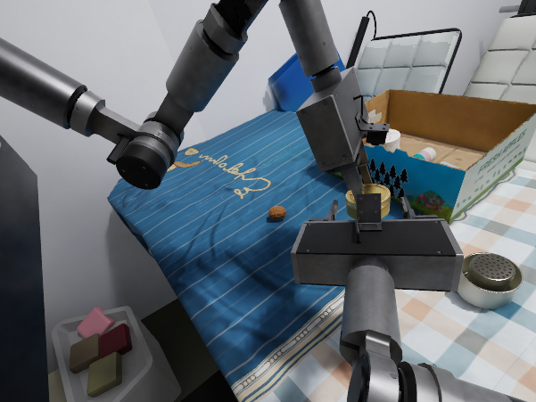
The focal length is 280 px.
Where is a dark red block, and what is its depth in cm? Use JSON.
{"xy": [118, 334], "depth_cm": 109.2}
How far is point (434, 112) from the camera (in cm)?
69.0
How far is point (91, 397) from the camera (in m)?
0.965
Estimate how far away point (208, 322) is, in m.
0.509
